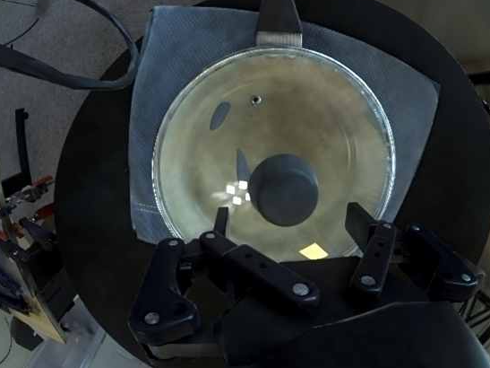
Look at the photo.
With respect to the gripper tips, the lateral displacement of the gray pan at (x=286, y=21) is 0.009 metres right.
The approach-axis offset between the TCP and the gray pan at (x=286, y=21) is 0.071 metres.
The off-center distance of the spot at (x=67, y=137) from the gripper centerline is 0.319 metres left.
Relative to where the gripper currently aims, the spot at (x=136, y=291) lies 0.248 metres left and 0.241 metres down.
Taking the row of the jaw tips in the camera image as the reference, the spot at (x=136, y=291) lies below it.
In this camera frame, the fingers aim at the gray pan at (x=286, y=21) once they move up.
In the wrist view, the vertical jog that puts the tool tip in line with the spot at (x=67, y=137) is 0.056 metres up.
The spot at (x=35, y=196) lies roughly 0.449 metres from the fingertips.
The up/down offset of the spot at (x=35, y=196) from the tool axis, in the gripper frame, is 0.039 metres down.
